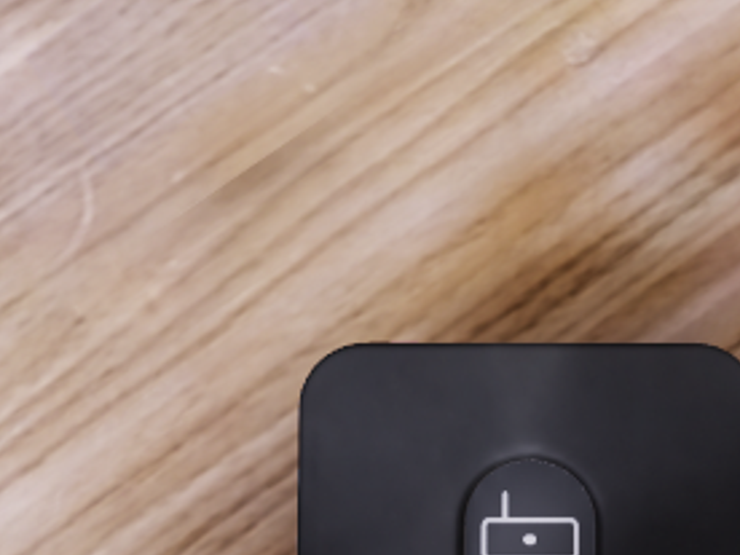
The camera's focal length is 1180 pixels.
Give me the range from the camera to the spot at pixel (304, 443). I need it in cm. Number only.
16.7
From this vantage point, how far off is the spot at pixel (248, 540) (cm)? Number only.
23.7
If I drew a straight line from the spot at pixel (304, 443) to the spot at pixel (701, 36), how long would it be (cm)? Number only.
13.1
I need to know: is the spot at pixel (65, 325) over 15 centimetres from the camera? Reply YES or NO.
YES
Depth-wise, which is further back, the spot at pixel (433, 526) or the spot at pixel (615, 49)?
spot at pixel (615, 49)
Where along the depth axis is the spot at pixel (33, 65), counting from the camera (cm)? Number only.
26.3
